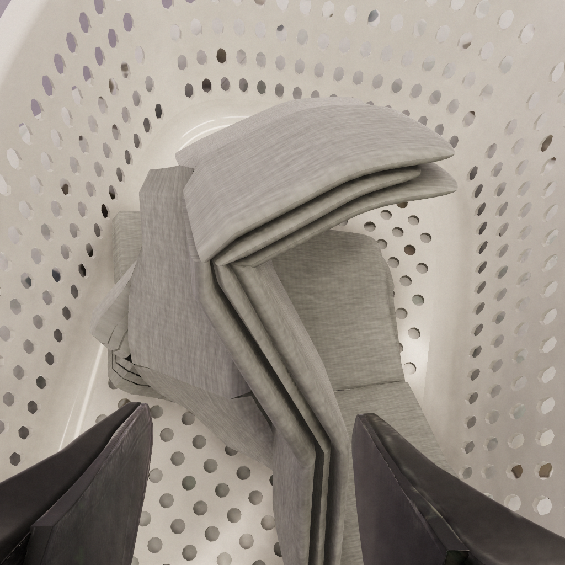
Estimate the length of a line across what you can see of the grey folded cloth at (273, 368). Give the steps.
Physical size ~ 14.0 cm
Edges: (272, 106), (275, 525)
Apparent size = sqrt((275 - 272)**2 + (525 - 106)**2) = 419 px
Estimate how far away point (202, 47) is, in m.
0.32
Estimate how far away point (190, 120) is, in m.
0.34
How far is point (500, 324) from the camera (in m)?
0.27
